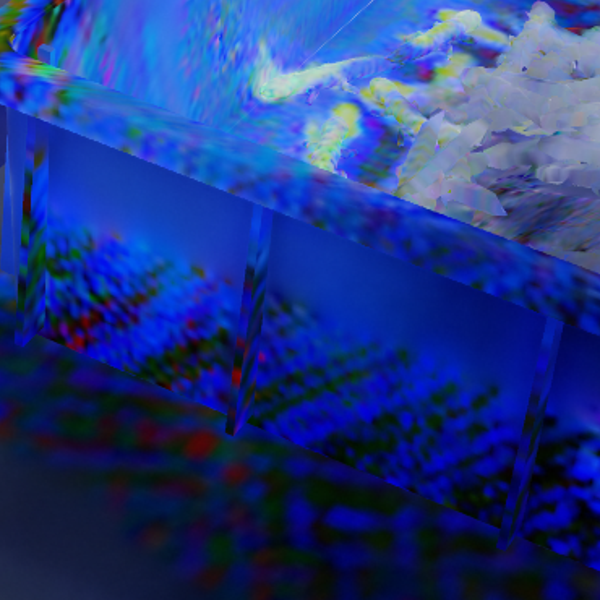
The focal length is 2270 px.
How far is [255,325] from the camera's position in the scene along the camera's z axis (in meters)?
0.936

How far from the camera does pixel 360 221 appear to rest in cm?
86.7

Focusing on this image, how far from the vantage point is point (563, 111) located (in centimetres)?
116.7

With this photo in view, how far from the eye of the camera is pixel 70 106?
90.6 centimetres

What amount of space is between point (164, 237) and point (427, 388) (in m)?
0.126

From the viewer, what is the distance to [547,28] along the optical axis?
1.254m

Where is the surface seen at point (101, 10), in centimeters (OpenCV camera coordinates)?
(-8.8, -12.8, 100.2)

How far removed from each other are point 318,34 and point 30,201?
33.1 cm

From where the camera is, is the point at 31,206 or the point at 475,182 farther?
the point at 475,182

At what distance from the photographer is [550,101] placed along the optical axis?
46.14 inches

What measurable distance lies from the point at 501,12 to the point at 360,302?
1.415 feet

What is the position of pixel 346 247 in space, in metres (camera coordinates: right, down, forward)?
(0.018, -0.021, 0.897)

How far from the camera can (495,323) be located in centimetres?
88.3

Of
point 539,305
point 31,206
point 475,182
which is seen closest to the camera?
point 539,305

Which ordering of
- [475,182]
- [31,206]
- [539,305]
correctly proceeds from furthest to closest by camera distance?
[475,182] → [31,206] → [539,305]

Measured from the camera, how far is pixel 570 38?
1.252 m

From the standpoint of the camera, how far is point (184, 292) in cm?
95.4

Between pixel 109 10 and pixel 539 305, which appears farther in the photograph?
pixel 109 10

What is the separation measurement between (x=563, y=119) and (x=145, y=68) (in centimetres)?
22.5

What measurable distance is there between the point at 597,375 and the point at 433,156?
27.3 centimetres

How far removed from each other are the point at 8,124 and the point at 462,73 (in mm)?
340

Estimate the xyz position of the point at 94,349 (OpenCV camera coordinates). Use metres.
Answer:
(-0.090, 0.022, 1.000)

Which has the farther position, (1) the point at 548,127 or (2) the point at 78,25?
(1) the point at 548,127
